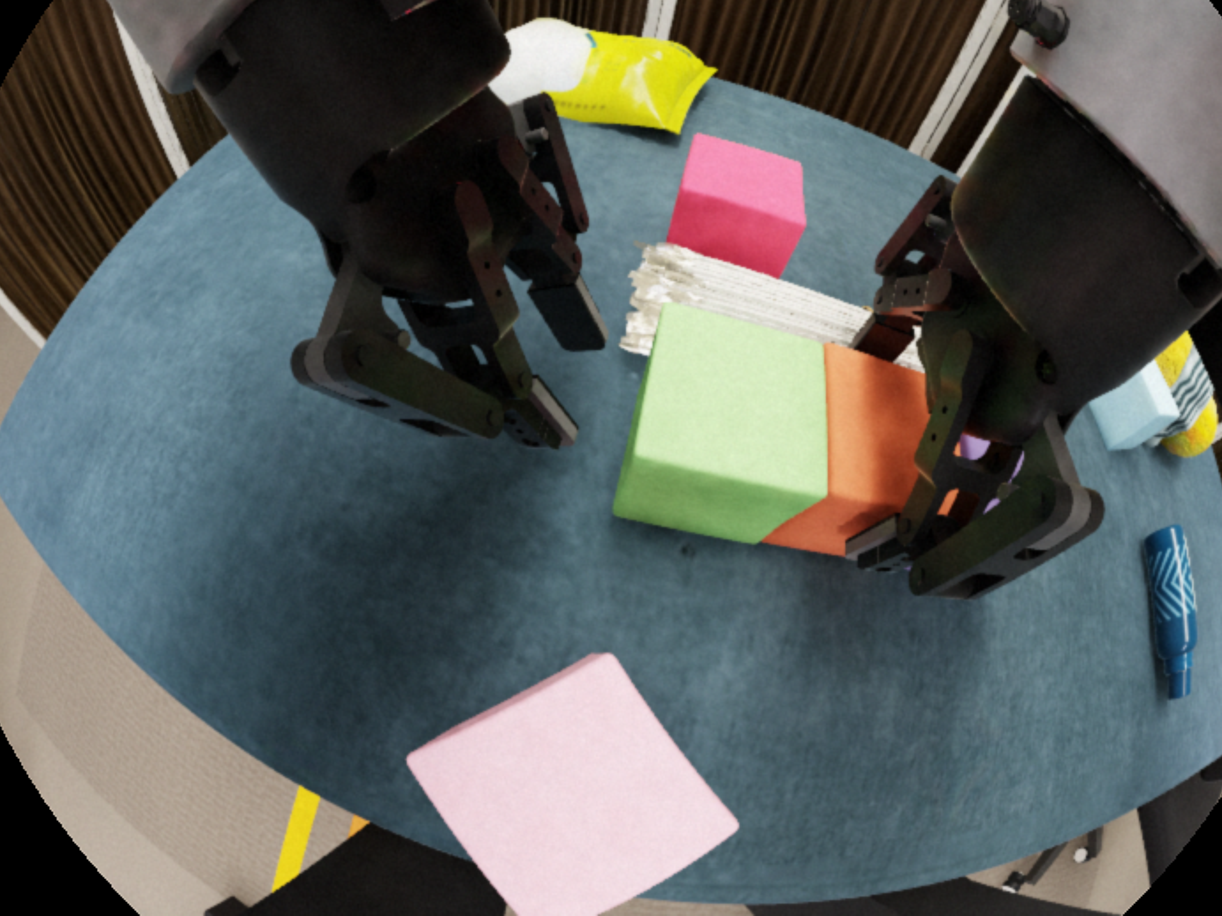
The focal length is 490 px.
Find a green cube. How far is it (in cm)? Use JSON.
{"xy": [756, 405], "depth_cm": 17.2}
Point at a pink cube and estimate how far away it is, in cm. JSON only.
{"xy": [520, 777], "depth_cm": 10.3}
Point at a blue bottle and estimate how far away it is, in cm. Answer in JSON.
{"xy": [1160, 554], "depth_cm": 22.0}
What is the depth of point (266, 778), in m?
0.556
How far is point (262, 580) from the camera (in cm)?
17.2
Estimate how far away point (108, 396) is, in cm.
19.3
